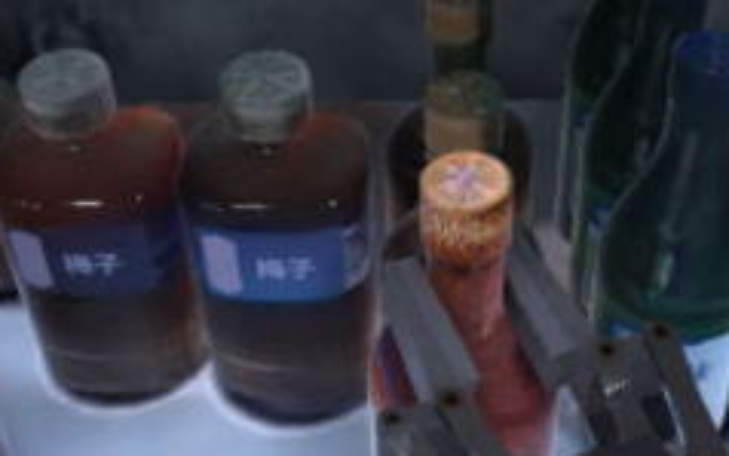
Prompt: Can you tell how far the spot at column 647, row 234 is from the camera? Answer in cm.
Response: About 44.4 centimetres from the camera.

Prompt: The spot at column 393, row 148 — depth? Answer in cm.
Response: The camera is 54.9 centimetres from the spot at column 393, row 148.

Prompt: Would you say the spot at column 396, row 445 or the spot at column 451, row 53 is farther from the camera?
Response: the spot at column 451, row 53

Prompt: Find which of the spot at column 415, row 154 and the spot at column 727, row 197 lies farther from the camera.
Response: Looks like the spot at column 415, row 154.

Prompt: Tell me the distance from the viewpoint to the spot at column 47, row 145. Answer in cm.
Response: Roughly 51.0 centimetres.

Prompt: How much distance lies between the spot at column 647, row 234 and the spot at column 451, row 53, point to point? Answer in cm.
Response: About 12.2 centimetres apart.

